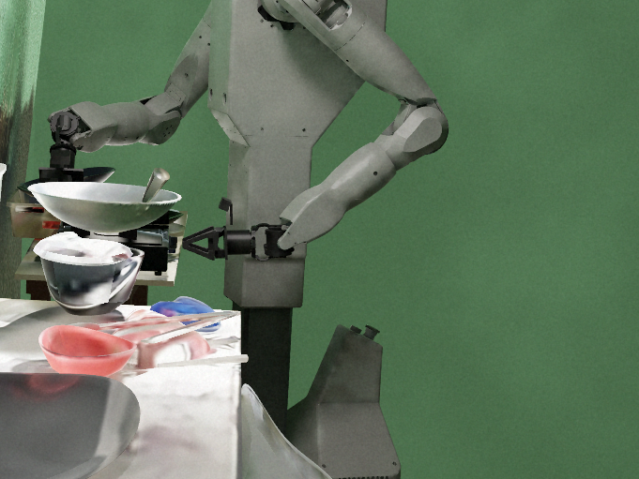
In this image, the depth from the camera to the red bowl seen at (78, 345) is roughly 11.1 ft.
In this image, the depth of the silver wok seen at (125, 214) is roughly 13.9 ft.
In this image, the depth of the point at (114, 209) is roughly 13.8 ft.
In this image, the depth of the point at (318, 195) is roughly 14.9 ft.
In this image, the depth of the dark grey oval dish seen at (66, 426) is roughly 9.6 ft.
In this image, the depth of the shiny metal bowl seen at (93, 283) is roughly 12.2 ft.
